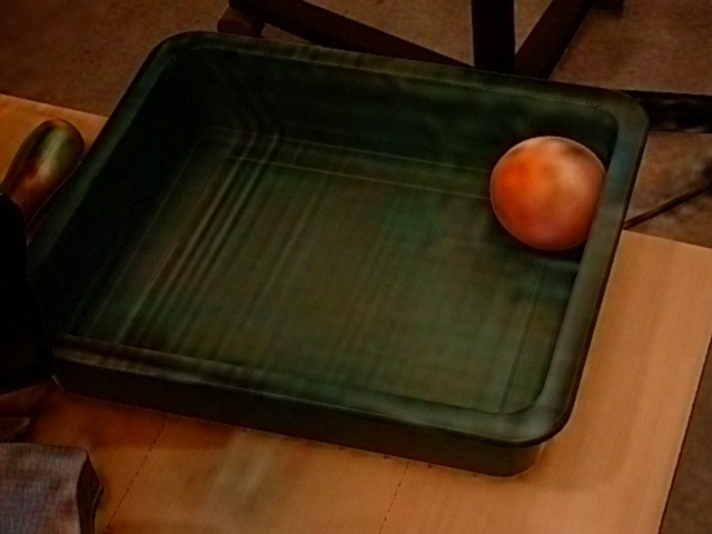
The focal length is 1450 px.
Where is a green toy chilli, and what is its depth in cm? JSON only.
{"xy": [47, 156], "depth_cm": 97.7}
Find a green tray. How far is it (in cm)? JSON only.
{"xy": [287, 302], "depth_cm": 91.5}
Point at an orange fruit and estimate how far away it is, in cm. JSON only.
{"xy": [536, 181], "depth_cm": 88.1}
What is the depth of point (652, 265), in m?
0.923
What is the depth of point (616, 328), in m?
0.891
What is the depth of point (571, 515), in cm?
80.5
